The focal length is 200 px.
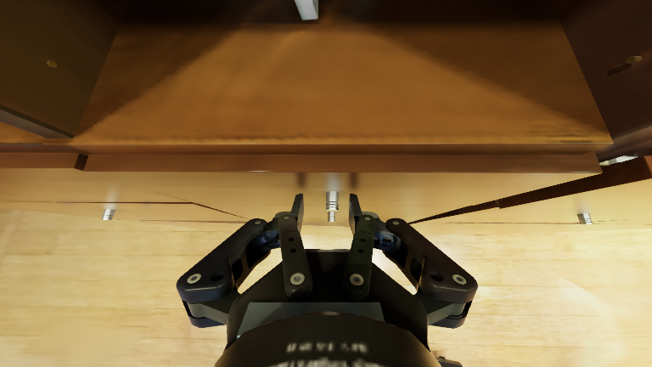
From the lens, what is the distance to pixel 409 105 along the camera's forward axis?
0.13 meters

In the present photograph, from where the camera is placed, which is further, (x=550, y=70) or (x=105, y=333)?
(x=105, y=333)

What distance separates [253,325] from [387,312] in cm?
5.2

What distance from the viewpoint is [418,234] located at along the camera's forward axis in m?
0.12

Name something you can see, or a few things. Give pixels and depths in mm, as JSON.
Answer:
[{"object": "drawer", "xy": [386, 184], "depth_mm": 159}]

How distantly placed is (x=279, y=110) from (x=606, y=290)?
1.88m

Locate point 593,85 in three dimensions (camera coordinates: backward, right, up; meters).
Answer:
(-0.128, 0.173, 0.063)

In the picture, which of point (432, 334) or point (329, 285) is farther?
point (432, 334)

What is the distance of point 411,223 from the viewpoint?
0.50 metres

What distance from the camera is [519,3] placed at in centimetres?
15.0

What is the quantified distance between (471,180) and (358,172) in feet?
0.28

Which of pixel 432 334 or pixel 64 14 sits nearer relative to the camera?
pixel 64 14

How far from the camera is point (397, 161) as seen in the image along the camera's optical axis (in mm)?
133

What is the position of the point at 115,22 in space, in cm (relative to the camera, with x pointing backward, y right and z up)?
(-14.9, -16.0, 12.2)

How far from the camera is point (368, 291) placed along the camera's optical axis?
0.284 ft

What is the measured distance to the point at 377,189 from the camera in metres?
0.17

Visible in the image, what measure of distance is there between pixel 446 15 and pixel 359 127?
11.8 centimetres

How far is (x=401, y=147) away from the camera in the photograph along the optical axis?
124 millimetres
